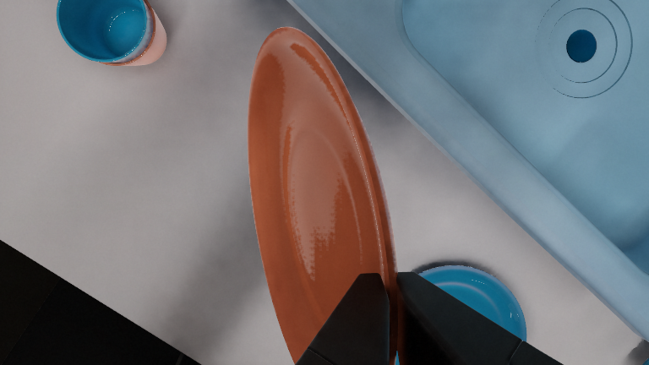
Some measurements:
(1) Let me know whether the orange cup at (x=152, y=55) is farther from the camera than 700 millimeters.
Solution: Nope
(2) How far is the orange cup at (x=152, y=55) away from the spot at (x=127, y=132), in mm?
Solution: 58 millimeters
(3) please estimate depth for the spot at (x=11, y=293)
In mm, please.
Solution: 989 millimeters
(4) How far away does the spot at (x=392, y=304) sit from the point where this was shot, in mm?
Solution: 97 millimeters
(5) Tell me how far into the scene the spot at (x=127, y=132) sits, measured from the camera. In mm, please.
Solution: 334 millimeters
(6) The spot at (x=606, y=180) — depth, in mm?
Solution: 320 millimeters
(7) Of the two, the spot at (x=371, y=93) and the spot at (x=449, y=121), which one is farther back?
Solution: The spot at (x=371, y=93)
